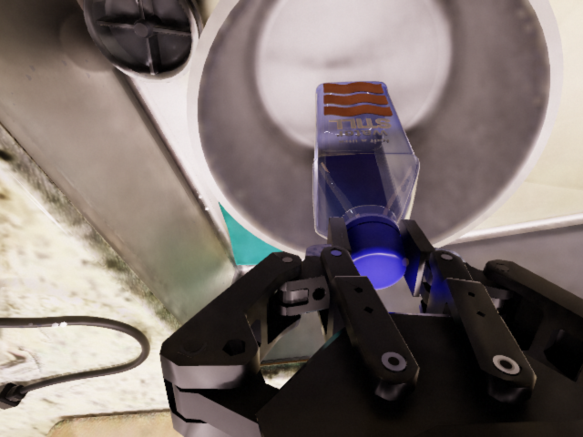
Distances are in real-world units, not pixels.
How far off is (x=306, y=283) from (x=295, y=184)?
17.8cm

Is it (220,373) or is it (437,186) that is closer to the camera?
(220,373)

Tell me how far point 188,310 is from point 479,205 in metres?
0.282

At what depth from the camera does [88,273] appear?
0.246 meters

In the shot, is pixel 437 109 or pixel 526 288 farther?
pixel 437 109

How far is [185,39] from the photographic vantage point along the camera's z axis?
272 millimetres

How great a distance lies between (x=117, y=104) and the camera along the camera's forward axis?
28.8 cm

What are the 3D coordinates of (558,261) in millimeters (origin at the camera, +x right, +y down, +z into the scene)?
(288, 47, 339)

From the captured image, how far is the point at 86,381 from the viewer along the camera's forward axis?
0.368m

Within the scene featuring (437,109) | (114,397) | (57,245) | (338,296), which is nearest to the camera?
(338,296)

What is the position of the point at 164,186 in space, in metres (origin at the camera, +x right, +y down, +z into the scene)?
(-0.123, -0.032, 0.332)

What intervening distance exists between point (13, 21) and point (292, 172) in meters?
0.207

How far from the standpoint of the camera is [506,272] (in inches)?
4.48

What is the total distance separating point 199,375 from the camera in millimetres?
79

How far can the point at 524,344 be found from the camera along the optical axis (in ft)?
0.371

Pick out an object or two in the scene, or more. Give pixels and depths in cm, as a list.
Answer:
- black power cord (13, 393): 36.3 cm
- water bottle (383, 167): 17.2 cm

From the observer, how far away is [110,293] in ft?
0.854

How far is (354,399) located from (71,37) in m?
0.304
